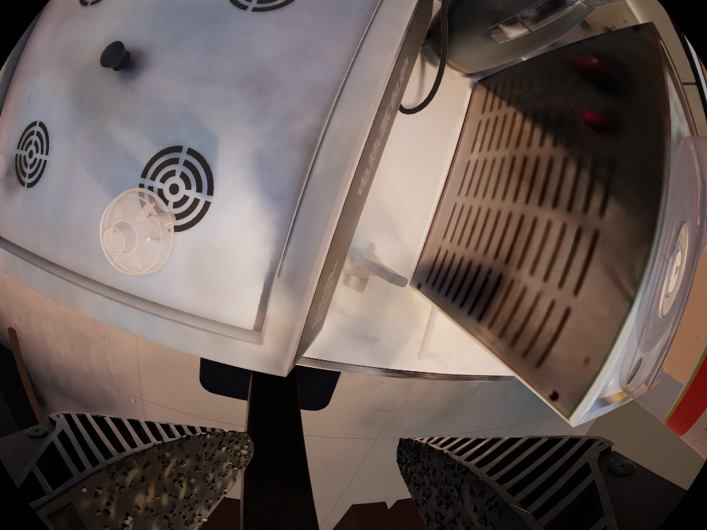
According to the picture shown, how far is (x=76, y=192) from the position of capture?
0.16 m

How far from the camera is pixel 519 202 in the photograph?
0.794ft

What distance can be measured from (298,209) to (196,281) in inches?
4.38

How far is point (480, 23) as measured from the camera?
0.21 meters

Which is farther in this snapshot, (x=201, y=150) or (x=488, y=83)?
(x=488, y=83)

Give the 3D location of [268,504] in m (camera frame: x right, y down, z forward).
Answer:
(-0.168, 0.470, 0.385)

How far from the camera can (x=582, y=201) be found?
0.556 ft

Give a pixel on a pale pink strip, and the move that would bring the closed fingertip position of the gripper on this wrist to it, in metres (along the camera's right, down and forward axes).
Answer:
[431,325], offset (0.136, 0.050, 0.366)

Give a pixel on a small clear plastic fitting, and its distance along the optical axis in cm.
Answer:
(136,228), 16.8 cm

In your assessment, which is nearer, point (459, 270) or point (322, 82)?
point (322, 82)

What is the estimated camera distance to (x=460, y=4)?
0.695 feet

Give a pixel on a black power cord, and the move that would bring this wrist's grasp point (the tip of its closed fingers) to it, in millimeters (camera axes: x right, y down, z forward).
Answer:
[406, 111], offset (77, -248, 247)

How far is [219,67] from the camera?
0.17 metres

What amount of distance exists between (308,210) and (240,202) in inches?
2.25

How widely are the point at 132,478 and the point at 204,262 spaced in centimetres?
21.2

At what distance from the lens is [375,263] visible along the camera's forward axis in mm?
299

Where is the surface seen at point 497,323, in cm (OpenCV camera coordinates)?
(13.7, 5.6, 23.7)

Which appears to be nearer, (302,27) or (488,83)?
(302,27)

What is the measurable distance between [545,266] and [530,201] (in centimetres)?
7.1

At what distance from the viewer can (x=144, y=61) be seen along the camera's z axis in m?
0.15
